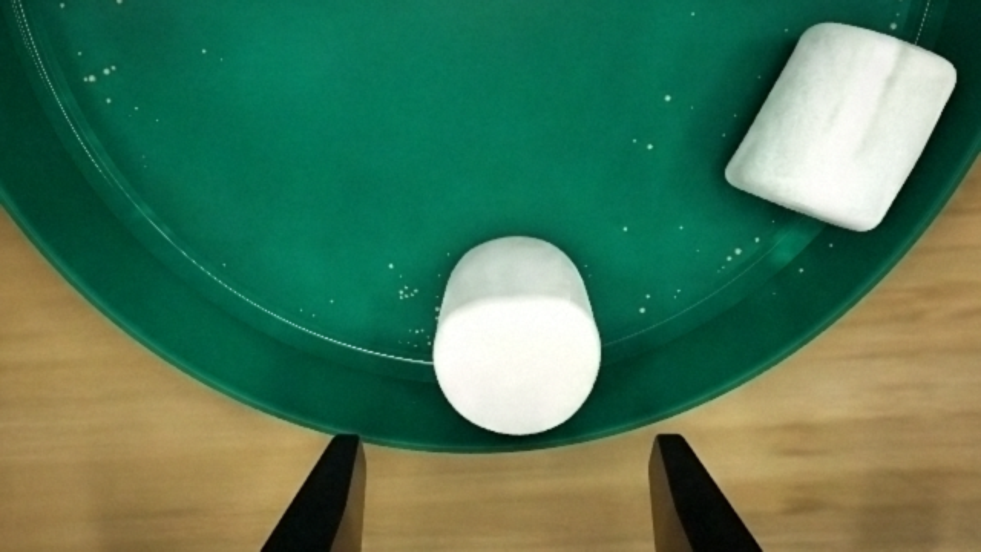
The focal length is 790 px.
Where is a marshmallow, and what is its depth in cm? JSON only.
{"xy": [505, 295], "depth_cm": 13.3}
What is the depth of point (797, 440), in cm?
17.8
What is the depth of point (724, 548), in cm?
10.6
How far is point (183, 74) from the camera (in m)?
0.147
